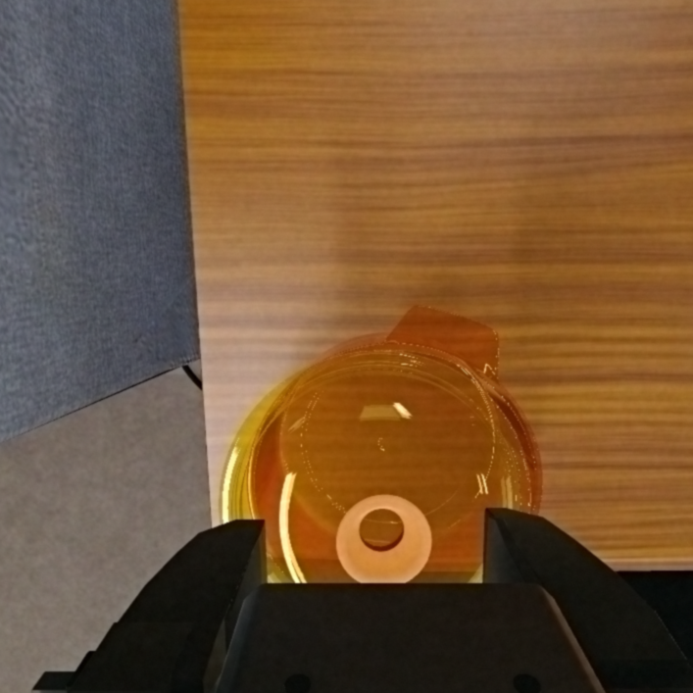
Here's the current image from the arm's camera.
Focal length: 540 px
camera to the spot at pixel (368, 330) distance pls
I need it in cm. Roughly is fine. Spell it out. Nineteen centimetres.
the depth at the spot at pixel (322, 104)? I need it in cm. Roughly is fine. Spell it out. Eighteen centimetres.
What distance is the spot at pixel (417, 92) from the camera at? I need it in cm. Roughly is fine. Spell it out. Seventeen centimetres.
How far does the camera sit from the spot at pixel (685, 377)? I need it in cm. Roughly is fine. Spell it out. Nineteen centimetres.
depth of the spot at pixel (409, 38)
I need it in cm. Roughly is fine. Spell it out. Seventeen centimetres.
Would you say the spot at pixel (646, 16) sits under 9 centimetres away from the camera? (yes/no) No.
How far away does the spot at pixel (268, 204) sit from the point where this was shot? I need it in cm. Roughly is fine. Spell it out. Eighteen centimetres.
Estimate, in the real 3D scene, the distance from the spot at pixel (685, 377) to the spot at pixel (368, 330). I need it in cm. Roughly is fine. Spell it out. Eleven centimetres.
